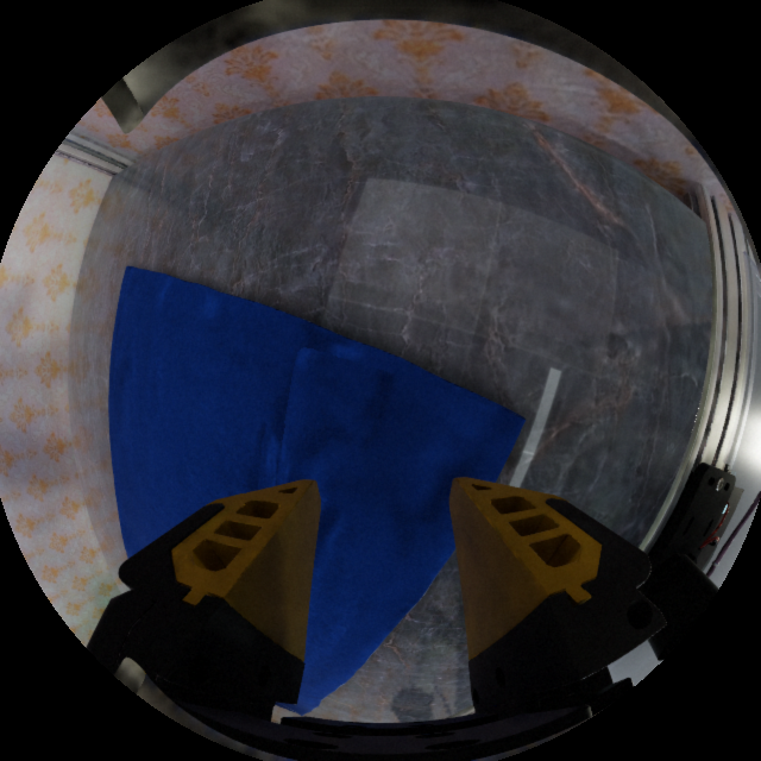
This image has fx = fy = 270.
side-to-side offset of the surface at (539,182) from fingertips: Right 82 millimeters.
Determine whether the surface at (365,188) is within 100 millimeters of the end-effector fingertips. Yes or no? No.
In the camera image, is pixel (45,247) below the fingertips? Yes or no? No.
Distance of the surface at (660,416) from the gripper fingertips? 159 millimeters.
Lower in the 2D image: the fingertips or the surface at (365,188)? The fingertips.
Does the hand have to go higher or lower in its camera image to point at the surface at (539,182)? Up.
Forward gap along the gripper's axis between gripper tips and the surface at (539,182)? 65 millimeters.
